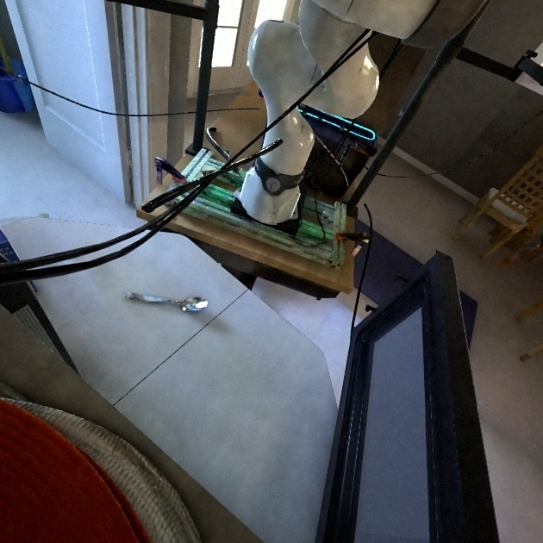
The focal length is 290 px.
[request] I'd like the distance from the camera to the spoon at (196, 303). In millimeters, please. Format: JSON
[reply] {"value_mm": 605}
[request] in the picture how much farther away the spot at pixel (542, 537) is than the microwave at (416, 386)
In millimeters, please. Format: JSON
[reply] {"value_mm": 845}
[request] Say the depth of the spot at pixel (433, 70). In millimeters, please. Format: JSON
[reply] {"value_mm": 672}
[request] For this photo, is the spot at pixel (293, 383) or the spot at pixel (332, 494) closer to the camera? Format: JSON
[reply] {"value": "spot at pixel (332, 494)"}
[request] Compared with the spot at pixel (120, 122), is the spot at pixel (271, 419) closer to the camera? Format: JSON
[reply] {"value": true}
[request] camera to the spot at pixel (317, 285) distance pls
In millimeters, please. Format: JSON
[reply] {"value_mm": 809}
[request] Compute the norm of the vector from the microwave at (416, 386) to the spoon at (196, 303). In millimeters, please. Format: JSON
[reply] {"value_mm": 426}
